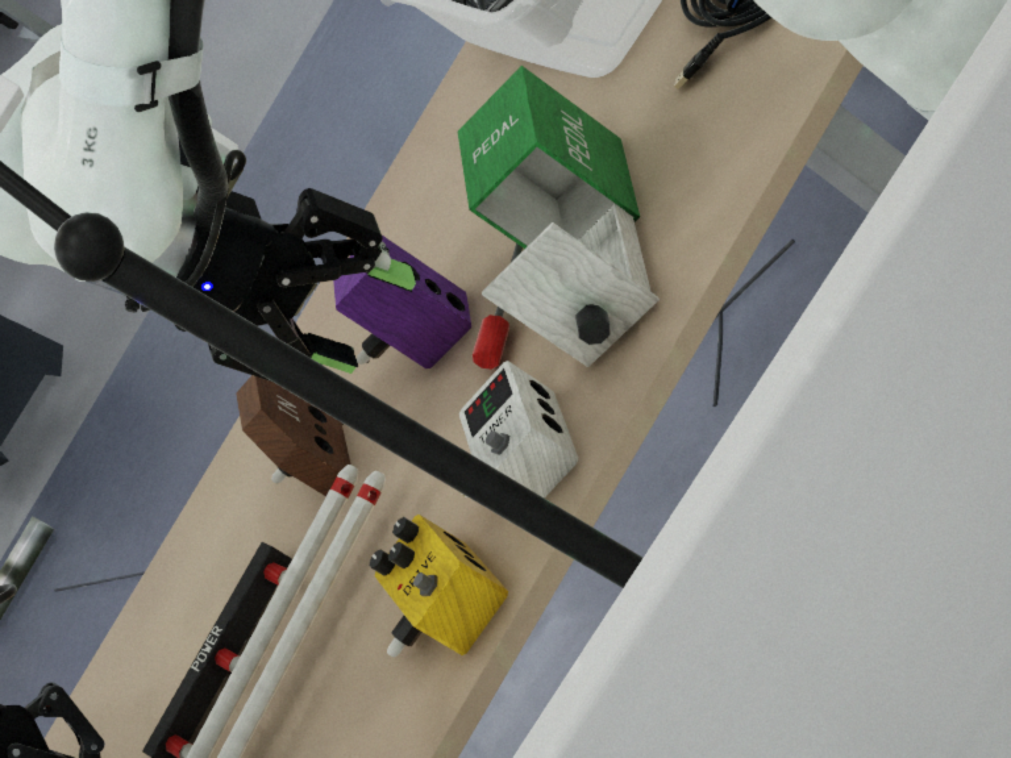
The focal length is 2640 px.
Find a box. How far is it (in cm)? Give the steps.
Location: (583, 292)
Opposite edges: (497, 229), (635, 198)
Apparent size = √((635 - 497)² + (229 - 198)²) = 141 px
True size ≈ 10.4 cm
Distance = focal length · true size / apparent size = 2640 · 10.4 / 141 = 194.7 cm
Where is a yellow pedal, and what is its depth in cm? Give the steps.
Location: (414, 571)
Opposite edges: (387, 649), (464, 542)
Apparent size = √((464 - 387)² + (649 - 542)²) = 132 px
True size ≈ 9.3 cm
Distance = focal length · true size / apparent size = 2640 · 9.3 / 132 = 186.0 cm
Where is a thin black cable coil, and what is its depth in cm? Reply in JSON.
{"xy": [754, 15], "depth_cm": 192.4}
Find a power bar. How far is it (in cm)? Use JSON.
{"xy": [229, 632], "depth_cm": 204.6}
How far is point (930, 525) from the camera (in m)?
1.02
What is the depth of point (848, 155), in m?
2.14
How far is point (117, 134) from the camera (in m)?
1.55
